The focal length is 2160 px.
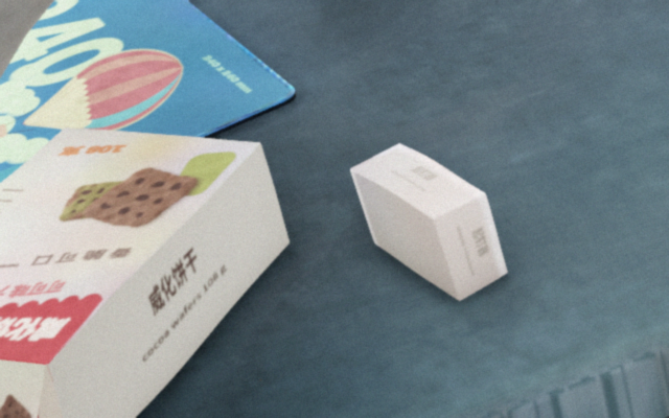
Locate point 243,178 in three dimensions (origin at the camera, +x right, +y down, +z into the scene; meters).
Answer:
(-0.035, -0.012, 0.838)

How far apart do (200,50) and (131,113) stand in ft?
0.19

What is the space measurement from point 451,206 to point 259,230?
94 mm

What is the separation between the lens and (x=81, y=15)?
110.9cm

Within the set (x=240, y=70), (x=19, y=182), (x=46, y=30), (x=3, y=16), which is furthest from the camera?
(x=46, y=30)

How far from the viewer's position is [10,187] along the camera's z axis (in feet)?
2.82

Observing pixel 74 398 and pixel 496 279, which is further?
pixel 496 279

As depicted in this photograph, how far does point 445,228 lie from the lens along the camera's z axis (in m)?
0.79

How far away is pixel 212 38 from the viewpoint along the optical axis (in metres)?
1.05

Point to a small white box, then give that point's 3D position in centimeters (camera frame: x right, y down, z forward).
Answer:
(400,182), at (2.5, -1.0, 81.3)

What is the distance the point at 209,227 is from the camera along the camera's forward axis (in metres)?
0.82

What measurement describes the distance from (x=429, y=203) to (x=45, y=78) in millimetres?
317

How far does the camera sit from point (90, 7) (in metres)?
1.11

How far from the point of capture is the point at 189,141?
861 millimetres

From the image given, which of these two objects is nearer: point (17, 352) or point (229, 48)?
point (17, 352)

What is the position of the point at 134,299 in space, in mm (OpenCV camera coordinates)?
(-73, 33, 785)

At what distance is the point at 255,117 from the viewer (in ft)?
3.19

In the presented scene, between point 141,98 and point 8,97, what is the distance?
0.250 ft
